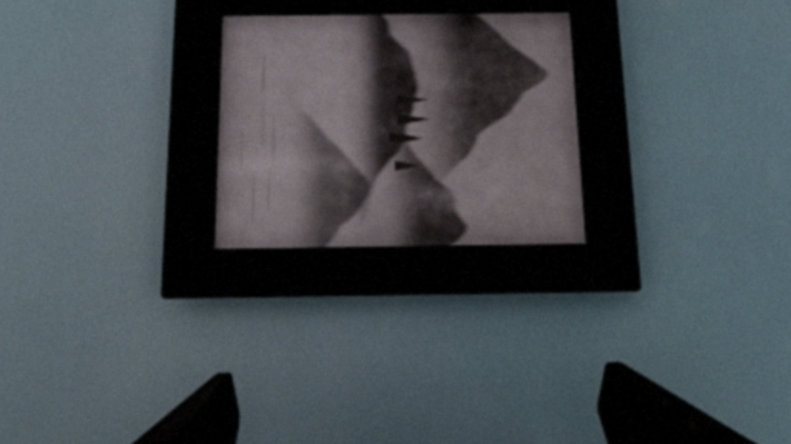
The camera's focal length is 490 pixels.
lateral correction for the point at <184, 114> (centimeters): 7.2 left
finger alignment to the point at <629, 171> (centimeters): 7.3 right, then 2.3 up
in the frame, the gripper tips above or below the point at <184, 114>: below
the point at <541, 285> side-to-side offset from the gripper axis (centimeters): 4.3 right
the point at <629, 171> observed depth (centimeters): 16.1
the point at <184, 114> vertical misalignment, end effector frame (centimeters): 3.9 up
